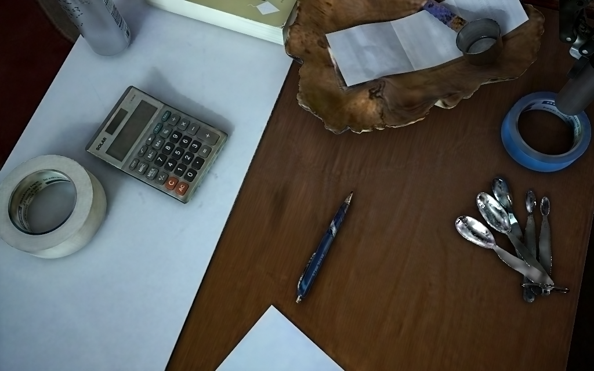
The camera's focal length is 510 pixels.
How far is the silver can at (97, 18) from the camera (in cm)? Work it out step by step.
Physical span ≈ 5.6 cm
Edge pixels: (79, 32), (116, 6)
Span in pixels = sqrt((116 - 79)^2 + (32 - 6)^2) = 45 px
Distance from the camera = focal length * physical span / span in pixels = 510 * 5.6 / 45 = 63.5 cm
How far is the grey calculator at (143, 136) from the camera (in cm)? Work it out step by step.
Physical span ≈ 14.4 cm
Edge pixels: (106, 117), (208, 170)
Span in pixels = sqrt((208 - 106)^2 + (170 - 117)^2) = 115 px
Distance from the camera = focal length * physical span / span in pixels = 510 * 14.4 / 115 = 63.9 cm
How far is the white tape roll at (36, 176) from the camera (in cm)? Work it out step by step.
Physical span ≈ 12.0 cm
Edge pixels: (53, 154), (53, 258)
Span in pixels = 258 - 154 = 104 px
Distance from the camera = focal length * physical span / span in pixels = 510 * 12.0 / 104 = 58.8 cm
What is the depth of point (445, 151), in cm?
61.6
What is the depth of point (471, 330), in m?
0.55
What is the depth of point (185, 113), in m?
0.65
